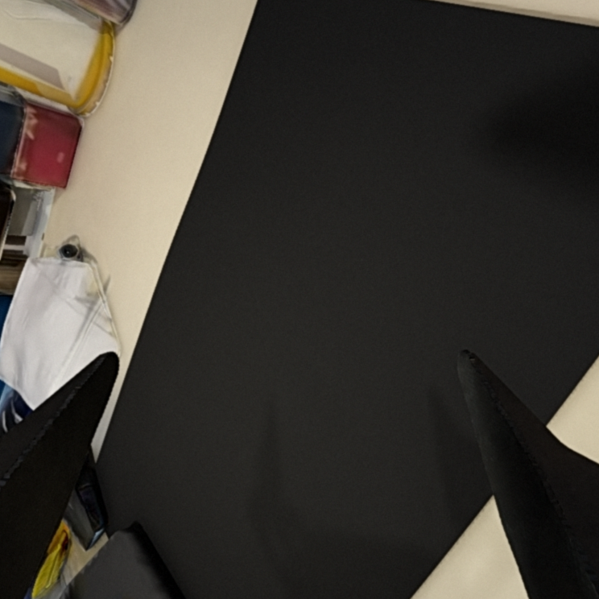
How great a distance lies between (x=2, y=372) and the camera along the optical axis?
1.503 feet

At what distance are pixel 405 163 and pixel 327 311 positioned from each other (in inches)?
3.69

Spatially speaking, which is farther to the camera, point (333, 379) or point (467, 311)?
point (333, 379)

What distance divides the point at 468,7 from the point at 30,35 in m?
0.379

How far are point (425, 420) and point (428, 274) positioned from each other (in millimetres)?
73

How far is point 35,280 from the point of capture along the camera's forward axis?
17.34 inches

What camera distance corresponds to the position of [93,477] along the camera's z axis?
16.42 inches

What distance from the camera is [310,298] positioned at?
0.229 m

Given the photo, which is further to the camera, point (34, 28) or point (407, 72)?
point (34, 28)

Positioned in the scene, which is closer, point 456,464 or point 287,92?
point 456,464

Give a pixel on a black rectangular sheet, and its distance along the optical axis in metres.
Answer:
(373, 223), 0.199 metres

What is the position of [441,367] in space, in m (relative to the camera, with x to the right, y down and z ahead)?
(0.070, 0.032, 0.181)

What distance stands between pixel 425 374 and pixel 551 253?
0.079 metres

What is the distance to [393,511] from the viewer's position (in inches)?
7.94

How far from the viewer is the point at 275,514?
0.840 ft

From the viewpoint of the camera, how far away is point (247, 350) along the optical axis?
26.6cm

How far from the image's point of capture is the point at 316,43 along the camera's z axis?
213 mm

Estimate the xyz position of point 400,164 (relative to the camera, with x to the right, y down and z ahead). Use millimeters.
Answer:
(53, -70, 186)
